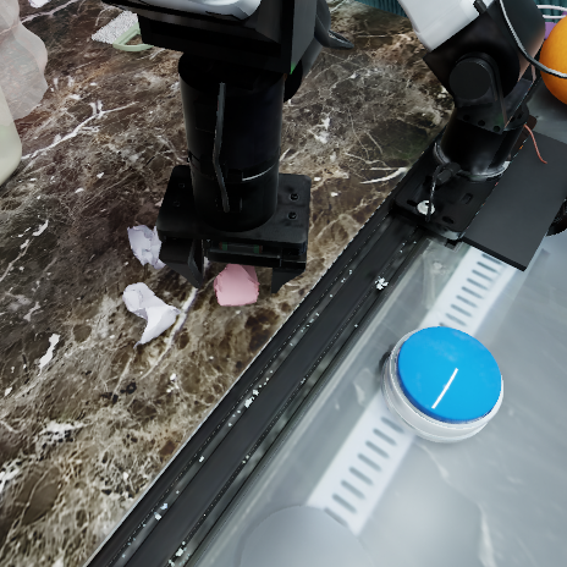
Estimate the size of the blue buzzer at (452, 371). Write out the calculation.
Physical size ≈ 8.1 cm
Edges: (401, 423), (481, 343)
Size in the image = √((481 − 401)² + (423 − 343)²) = 113 px
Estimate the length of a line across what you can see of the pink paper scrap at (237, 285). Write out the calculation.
Physical size ≈ 3.9 cm
Edges: (213, 285), (259, 285)
Size in the image = 259 − 213 = 46 px
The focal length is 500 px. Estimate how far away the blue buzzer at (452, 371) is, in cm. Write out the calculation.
Distance = focal length × physical size ÷ size in the image = 500 × 8.1 ÷ 113 = 35.8 cm
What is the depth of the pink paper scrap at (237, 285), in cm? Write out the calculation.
Distance = focal length × physical size ÷ size in the image = 500 × 3.9 ÷ 46 = 42.4 cm
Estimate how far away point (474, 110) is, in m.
0.414
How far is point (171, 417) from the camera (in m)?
0.370
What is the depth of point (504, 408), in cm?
36.4
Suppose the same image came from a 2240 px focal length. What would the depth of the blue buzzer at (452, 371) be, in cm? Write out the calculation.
Distance = focal length × physical size ÷ size in the image = 2240 × 8.1 ÷ 113 = 160.6 cm
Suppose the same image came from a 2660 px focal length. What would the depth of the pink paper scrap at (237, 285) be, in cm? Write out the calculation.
Distance = focal length × physical size ÷ size in the image = 2660 × 3.9 ÷ 46 = 225.5 cm
